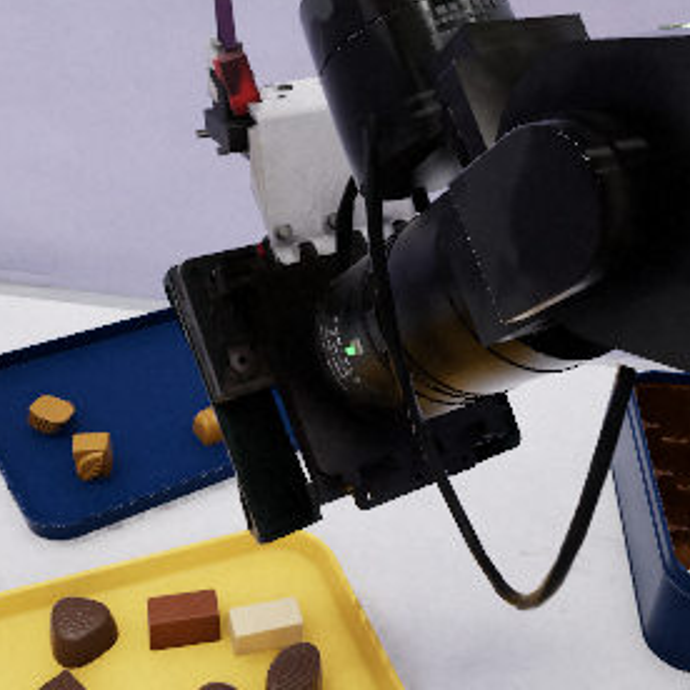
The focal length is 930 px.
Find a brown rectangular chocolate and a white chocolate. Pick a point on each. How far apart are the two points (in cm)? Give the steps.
Brown rectangular chocolate: pixel (166, 623), depth ≈ 45.6 cm
White chocolate: pixel (273, 621), depth ≈ 46.0 cm
Gap across the image ≈ 5.2 cm
Depth gap = 46.0 - 45.6 = 0.4 cm
Total distance = √(gap across the image² + depth gap²) = √(5.2² + 0.4²) = 5.2 cm
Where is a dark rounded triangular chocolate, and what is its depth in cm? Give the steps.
Position in the image: (78, 628)
Edges: (50, 633), (119, 633)
Span in pixels = 119 - 50 = 69 px
Real span ≈ 3.3 cm
Depth = focal length × real span / span in pixels = 930 × 3.3 / 69 = 44.5 cm
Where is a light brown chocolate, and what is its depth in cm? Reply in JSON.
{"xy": [46, 416], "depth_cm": 59.2}
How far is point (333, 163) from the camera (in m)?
0.327
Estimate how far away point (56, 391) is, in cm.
63.9
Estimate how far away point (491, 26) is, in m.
0.217
